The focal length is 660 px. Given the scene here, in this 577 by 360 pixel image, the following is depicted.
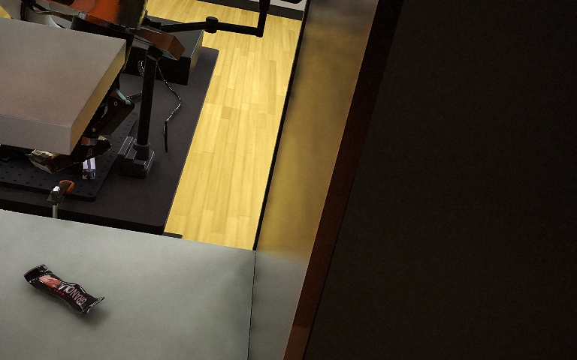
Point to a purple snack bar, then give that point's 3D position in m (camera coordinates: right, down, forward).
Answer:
(58, 288), at (-0.374, 0.177, 1.081)

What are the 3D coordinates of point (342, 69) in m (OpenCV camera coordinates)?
(0.049, -0.101, 0.603)

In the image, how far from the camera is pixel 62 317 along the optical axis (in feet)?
3.457

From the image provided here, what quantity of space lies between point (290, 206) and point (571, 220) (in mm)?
357

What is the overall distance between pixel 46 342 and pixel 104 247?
0.267 metres

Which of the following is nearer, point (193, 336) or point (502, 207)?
point (502, 207)

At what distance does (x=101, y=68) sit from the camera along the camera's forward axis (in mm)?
632

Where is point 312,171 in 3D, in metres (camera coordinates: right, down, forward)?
(0.025, -0.009, 0.683)

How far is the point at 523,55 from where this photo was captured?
0.506m

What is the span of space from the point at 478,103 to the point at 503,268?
164 millimetres

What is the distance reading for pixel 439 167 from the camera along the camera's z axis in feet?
1.805

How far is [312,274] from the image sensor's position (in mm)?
603

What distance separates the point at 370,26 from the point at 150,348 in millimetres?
708

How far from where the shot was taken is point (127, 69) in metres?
2.006

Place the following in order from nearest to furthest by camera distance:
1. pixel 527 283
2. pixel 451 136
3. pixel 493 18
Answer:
pixel 493 18, pixel 451 136, pixel 527 283

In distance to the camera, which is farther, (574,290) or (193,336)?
(193,336)

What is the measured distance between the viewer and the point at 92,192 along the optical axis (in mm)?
1378

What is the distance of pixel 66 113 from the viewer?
54.5cm
